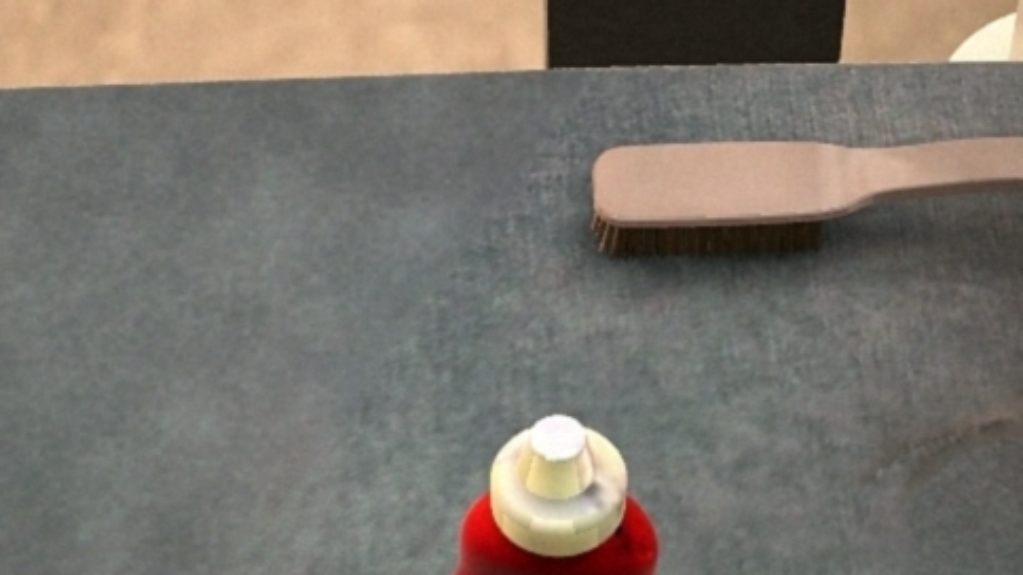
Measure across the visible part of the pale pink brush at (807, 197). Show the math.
True span: about 4.3 cm
Endpoints: (806, 142), (809, 249)
Span in the image = sqrt((809 - 806)^2 + (249 - 142)^2) = 107 px
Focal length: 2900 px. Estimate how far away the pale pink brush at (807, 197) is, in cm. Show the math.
Distance from the camera = focal length * true span / span in the image = 2900 * 4.3 / 107 = 116.5 cm
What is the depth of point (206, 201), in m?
1.206
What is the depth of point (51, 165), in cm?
122.3
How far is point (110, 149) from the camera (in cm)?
122.6
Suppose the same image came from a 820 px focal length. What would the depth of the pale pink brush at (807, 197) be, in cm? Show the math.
Distance from the camera = focal length * true span / span in the image = 820 * 4.3 / 107 = 33.0 cm
